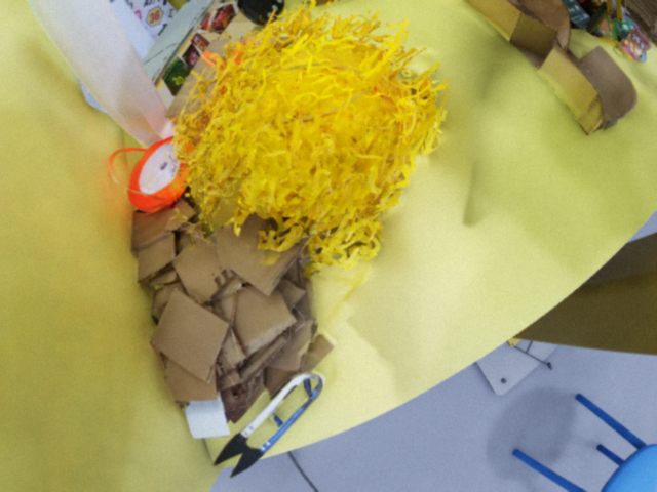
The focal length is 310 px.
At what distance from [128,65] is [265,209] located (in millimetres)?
196

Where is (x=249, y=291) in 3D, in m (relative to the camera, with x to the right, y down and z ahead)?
(-0.060, 0.035, 0.229)

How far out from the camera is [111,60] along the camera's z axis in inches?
7.40

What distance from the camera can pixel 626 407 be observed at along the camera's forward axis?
28.64 inches

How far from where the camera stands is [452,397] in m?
0.88

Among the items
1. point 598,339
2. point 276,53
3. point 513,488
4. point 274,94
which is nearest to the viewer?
point 274,94

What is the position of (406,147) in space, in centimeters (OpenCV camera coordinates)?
(5.2, -6.6, 19.3)

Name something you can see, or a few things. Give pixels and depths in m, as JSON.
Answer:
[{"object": "white curled sticker sheet", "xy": [92, 29], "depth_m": 0.153}, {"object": "blue stool", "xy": [585, 401], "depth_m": 0.728}, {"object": "shredded paper tuft", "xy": [350, 162], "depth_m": 0.222}, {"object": "thread snips", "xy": [233, 450], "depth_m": 0.221}, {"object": "open brown cardboard box", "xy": [541, 24], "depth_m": 0.243}]

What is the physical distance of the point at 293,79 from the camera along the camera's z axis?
21.8 cm

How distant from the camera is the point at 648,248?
305mm

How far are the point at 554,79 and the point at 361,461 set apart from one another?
112.6cm

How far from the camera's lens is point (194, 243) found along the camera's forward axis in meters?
0.24

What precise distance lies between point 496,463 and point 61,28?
1426 millimetres

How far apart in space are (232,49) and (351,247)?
0.20 metres

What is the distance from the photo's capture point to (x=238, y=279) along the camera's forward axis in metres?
0.23

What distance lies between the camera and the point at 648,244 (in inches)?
12.33

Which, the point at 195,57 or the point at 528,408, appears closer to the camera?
the point at 195,57
